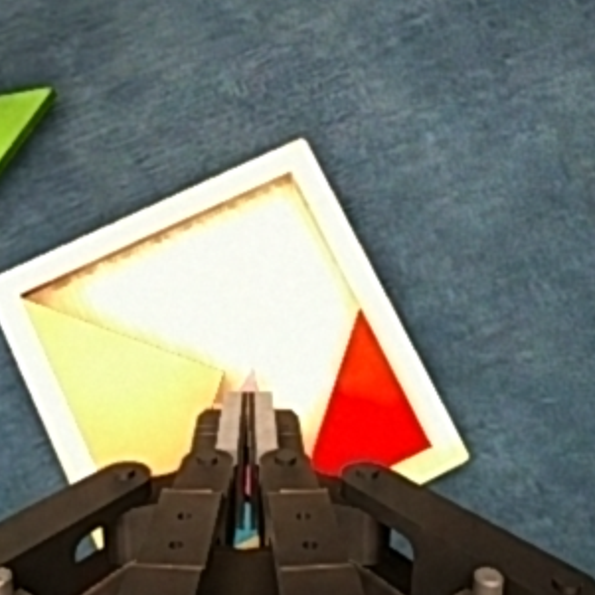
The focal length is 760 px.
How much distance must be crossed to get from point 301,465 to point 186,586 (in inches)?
2.19

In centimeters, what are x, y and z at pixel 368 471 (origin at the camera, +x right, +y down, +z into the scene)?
(1.5, 3.8, 16.6)

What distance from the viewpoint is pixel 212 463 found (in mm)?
170

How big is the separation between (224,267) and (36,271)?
2.39 inches

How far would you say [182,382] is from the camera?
0.784ft

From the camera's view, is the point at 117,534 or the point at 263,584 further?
the point at 117,534

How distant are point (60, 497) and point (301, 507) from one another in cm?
5.1

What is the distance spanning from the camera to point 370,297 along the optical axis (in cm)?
24.9

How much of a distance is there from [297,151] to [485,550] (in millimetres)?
152

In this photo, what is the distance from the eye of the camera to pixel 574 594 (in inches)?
5.19

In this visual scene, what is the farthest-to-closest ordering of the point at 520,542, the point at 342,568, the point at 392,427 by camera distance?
the point at 392,427
the point at 520,542
the point at 342,568

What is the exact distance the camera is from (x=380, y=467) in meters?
0.17

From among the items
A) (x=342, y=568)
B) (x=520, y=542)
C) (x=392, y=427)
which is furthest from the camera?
(x=392, y=427)

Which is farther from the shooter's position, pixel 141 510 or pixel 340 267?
pixel 340 267

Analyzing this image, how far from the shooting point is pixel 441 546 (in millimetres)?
147

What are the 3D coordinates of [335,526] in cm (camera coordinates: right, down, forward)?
(0.7, 4.2, 14.0)

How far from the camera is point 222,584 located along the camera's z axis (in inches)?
5.23

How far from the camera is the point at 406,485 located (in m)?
0.16

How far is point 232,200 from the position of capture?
0.836 feet

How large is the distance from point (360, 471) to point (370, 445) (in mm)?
75

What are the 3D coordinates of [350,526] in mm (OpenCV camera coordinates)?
(11, 50, 166)

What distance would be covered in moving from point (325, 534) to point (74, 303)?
0.14 meters

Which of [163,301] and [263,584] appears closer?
[263,584]
